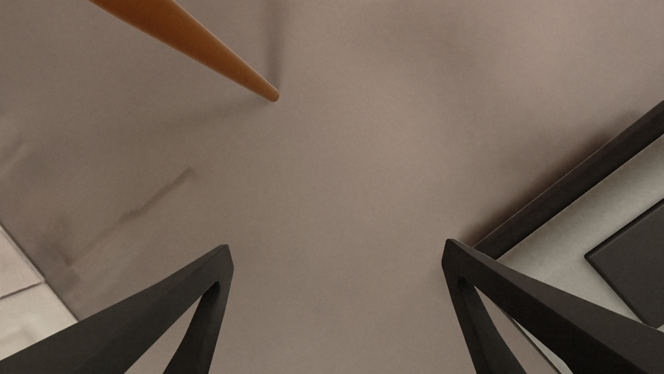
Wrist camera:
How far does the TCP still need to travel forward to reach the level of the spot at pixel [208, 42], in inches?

11.5 inches

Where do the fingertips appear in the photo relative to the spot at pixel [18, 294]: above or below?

above

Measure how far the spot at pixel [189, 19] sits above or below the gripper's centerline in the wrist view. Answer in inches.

up: 3.7 inches

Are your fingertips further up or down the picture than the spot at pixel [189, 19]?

down

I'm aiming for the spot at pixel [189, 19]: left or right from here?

left

